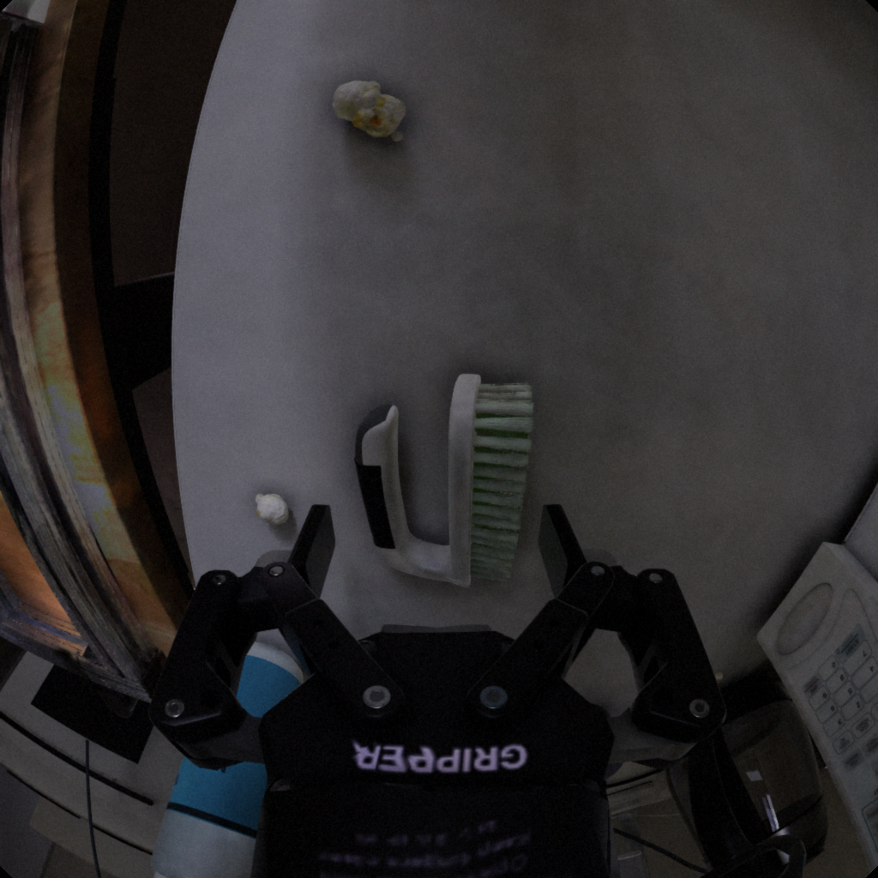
pixel (856,417) left/right of gripper:
right
jaw tips to pixel (540,18) forward along the gripper's pointing direction:
0.6in
pixel (540,18) horizontal side vs hand:
right
L/R offset from the fingertips to pixel (352,27):
left 1.3in
fingers to pixel (856,417) forward along the gripper's pointing direction:
0.7in
pixel (856,417) vertical alignment error from the gripper axis, hand camera:
up 1.5in
